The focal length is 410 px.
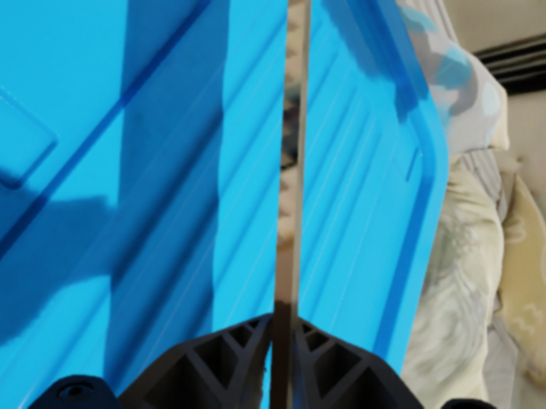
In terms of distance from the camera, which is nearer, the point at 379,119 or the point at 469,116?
the point at 379,119

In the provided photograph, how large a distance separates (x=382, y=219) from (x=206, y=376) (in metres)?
0.377

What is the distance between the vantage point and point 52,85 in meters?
0.187

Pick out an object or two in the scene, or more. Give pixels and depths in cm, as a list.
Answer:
- beige cushion (529, 260): 104.9 cm

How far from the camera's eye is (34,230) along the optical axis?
0.174m

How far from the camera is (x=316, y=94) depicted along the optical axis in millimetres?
327

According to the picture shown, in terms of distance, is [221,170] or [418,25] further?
[418,25]

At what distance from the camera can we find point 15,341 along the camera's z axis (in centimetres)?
16.8

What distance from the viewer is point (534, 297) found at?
41.19 inches

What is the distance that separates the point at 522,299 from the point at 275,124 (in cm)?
100.6

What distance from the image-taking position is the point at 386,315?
0.417 meters

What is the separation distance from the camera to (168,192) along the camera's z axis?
0.225 meters

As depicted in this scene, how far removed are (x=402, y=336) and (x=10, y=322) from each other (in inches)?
14.05

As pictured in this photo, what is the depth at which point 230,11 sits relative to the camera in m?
0.258

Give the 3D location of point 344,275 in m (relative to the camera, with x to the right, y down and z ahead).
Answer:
(0.061, 0.061, 0.352)

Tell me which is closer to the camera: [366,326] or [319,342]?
[319,342]

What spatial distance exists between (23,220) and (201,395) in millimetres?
144

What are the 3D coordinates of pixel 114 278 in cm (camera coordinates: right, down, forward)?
(-7.8, 3.7, 20.1)
